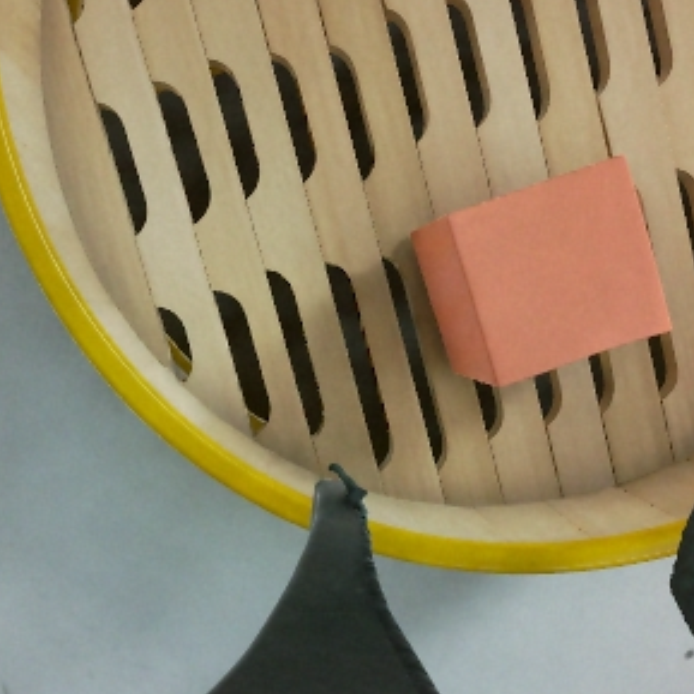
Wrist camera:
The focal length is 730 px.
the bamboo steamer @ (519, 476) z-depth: 0.18 m
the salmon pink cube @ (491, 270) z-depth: 0.14 m
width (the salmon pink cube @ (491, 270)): 0.05 m
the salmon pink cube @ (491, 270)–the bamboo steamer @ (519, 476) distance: 0.06 m
